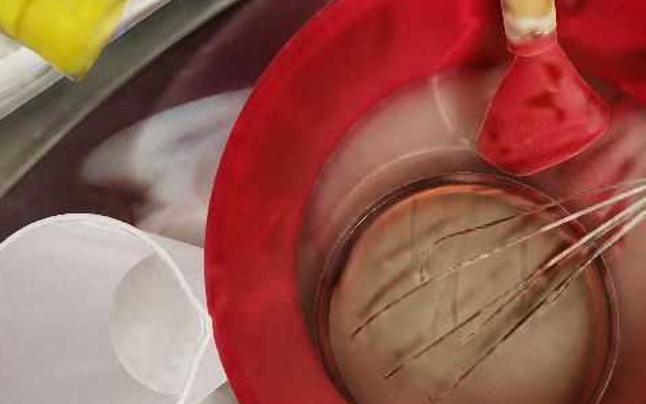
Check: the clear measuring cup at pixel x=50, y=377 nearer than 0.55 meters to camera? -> yep
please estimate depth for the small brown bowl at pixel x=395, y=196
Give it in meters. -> 0.42 meters or so.
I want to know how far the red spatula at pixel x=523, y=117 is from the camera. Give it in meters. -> That's 0.38 meters.
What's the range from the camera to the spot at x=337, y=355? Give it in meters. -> Looks like 0.42 meters.
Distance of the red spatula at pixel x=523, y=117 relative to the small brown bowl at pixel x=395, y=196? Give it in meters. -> I'd say 0.06 meters.
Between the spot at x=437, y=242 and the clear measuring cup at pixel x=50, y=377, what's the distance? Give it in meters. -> Straight line: 0.16 meters.
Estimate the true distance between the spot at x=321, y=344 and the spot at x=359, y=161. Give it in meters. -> Looks like 0.08 meters.
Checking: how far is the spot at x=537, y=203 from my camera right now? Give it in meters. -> Looks like 0.41 meters.
